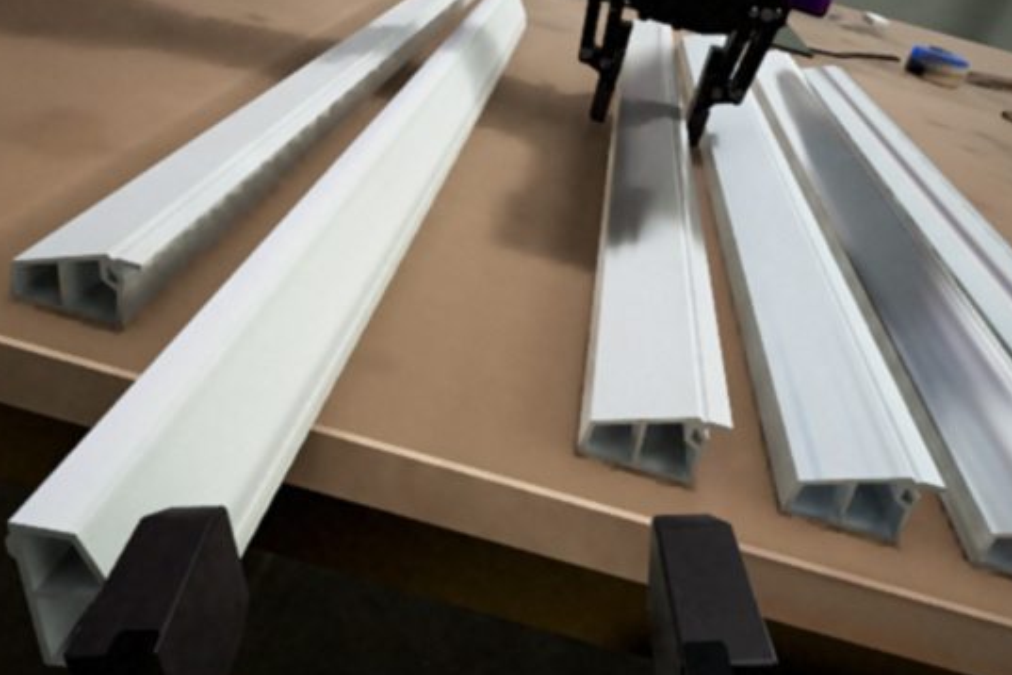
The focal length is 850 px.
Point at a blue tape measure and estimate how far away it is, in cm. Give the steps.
Pixel: (937, 66)
Edges: (910, 53), (964, 80)
Span in pixels = √((964 - 910)² + (80 - 53)²) = 60 px
True span ≈ 5.4 cm
Distance from the camera = focal length × true span / span in pixels = 850 × 5.4 / 60 = 76.5 cm
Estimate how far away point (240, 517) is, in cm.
14.8
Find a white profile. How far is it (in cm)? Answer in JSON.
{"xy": [813, 329], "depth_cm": 25.0}
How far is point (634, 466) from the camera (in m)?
0.20
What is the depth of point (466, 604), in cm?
22.4
